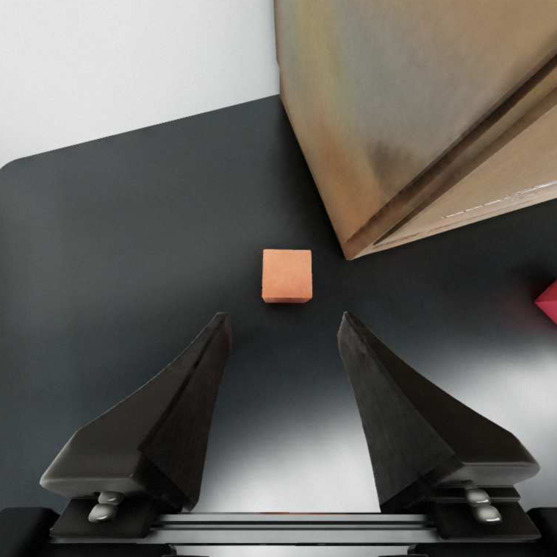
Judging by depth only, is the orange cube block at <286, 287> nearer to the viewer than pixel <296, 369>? Yep.
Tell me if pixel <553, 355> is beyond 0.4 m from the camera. Nope.
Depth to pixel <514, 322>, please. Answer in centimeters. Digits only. 16.1
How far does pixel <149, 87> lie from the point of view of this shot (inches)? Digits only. 6.9
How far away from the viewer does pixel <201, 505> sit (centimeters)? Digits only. 13.1
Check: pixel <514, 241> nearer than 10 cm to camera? Nope.
